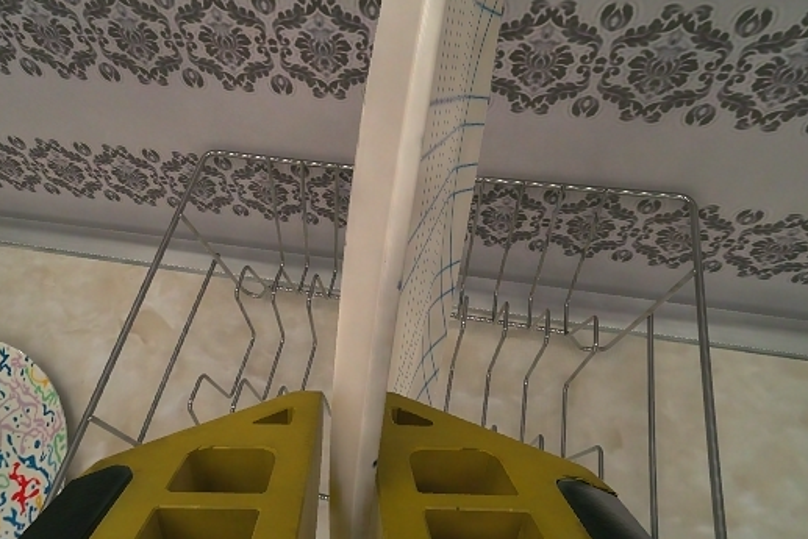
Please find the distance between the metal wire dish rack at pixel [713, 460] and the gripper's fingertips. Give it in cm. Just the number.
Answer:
25.5
